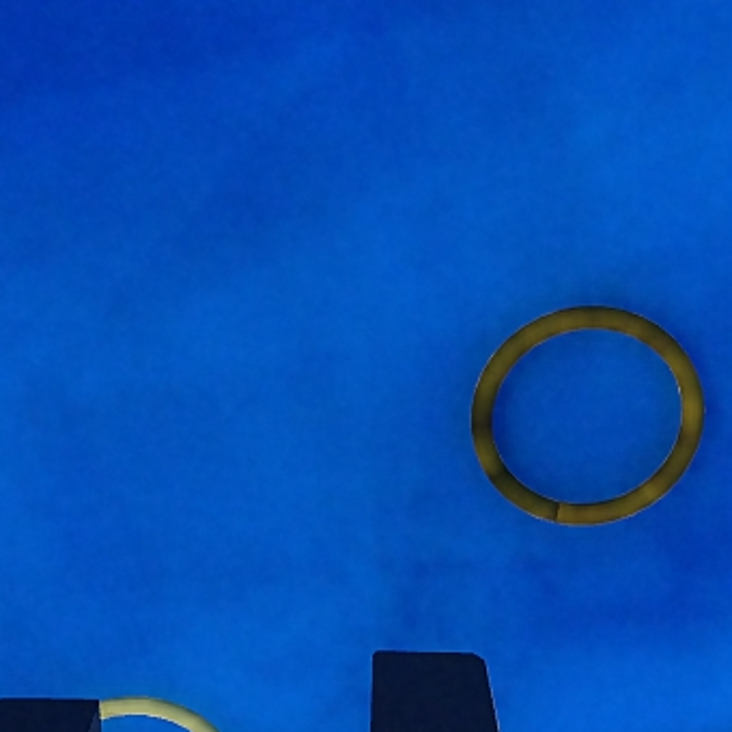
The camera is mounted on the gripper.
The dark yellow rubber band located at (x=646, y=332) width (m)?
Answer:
0.020
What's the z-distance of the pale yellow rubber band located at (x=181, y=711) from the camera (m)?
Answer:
0.139
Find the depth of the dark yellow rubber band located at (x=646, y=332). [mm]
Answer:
123
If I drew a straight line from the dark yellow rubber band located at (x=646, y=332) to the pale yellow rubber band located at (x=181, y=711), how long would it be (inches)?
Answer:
2.3
